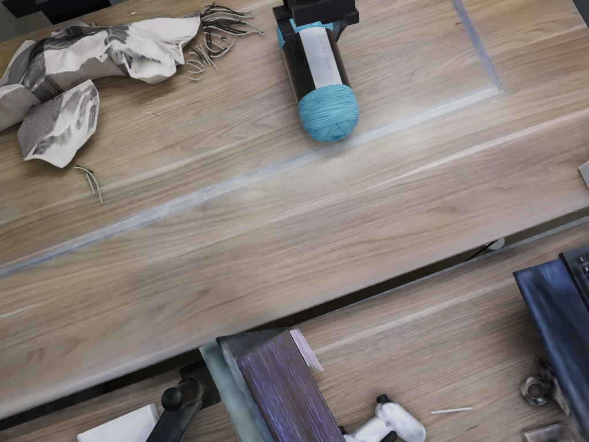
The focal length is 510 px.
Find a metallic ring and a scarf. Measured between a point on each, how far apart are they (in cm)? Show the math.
Metallic ring: pixel (526, 383), depth ≈ 91.2 cm
Scarf: pixel (146, 50), depth ≈ 97.7 cm
Offset across the image ≈ 93.8 cm
Depth offset = 97.7 − 91.2 = 6.5 cm
Straight-line distance = √(offset across the image² + depth offset²) = √(93.8² + 6.5²) = 94.0 cm
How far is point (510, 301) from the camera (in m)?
0.96
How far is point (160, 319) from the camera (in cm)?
90.9
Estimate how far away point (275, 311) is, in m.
0.90
